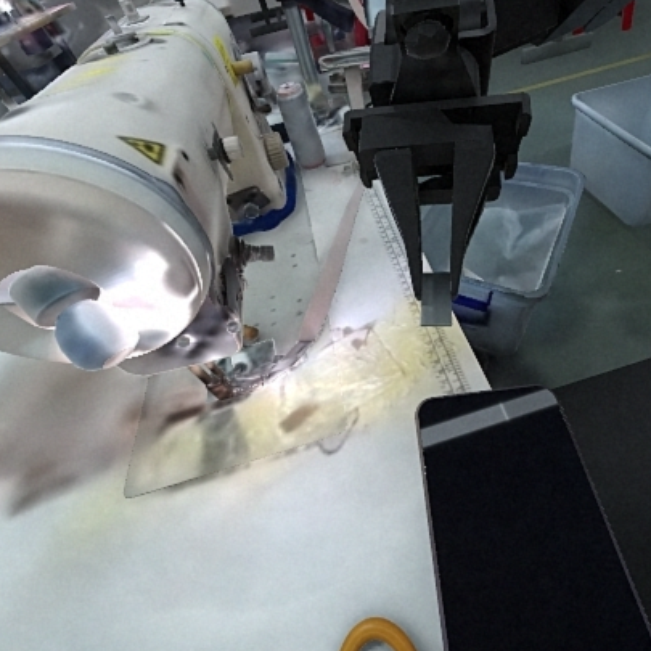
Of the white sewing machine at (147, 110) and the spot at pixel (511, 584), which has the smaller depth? The spot at pixel (511, 584)
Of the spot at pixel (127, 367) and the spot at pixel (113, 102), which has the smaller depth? The spot at pixel (113, 102)
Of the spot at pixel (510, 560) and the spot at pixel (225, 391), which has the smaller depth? The spot at pixel (510, 560)
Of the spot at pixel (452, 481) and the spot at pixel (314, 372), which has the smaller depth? The spot at pixel (452, 481)
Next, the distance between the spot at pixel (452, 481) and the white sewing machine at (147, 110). 25.3 cm
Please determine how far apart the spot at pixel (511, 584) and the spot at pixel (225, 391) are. 25.1 cm
